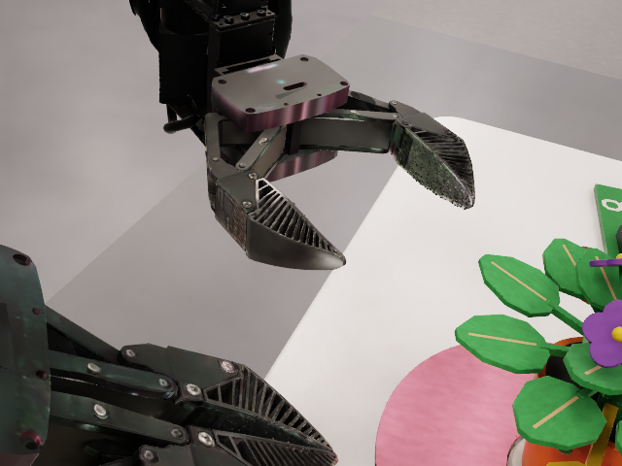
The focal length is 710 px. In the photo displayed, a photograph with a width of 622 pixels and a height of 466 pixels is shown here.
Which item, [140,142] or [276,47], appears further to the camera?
[140,142]

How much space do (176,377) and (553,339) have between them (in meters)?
0.369

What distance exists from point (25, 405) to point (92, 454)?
0.037 m

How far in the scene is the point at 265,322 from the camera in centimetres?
163.1

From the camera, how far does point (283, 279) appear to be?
1761 mm

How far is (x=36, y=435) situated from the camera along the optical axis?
0.557ft

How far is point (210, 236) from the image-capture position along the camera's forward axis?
1.863 m

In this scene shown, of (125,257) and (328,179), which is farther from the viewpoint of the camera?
(328,179)

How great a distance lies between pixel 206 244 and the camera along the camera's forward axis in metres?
1.835

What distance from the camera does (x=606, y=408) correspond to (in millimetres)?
298

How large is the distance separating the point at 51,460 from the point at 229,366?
76mm

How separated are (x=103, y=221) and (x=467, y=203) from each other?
5.203 feet

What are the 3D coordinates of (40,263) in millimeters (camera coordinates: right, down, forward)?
(-646, 73, 1699)

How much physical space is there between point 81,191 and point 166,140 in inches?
14.67

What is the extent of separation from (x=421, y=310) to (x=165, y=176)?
5.313ft

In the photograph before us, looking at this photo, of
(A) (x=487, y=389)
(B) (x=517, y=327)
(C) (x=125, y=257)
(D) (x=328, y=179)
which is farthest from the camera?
(D) (x=328, y=179)

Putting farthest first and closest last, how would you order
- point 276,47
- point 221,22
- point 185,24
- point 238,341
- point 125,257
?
point 125,257 → point 238,341 → point 276,47 → point 185,24 → point 221,22

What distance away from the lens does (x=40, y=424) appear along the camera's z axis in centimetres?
17.3

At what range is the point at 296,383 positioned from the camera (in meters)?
0.470

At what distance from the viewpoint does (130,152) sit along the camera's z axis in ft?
7.030

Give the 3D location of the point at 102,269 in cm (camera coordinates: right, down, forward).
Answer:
(-50.1, 8.8, 170.9)

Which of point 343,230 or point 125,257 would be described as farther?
point 343,230

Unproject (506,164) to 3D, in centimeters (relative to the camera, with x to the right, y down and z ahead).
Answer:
(20.4, -7.1, 73.9)
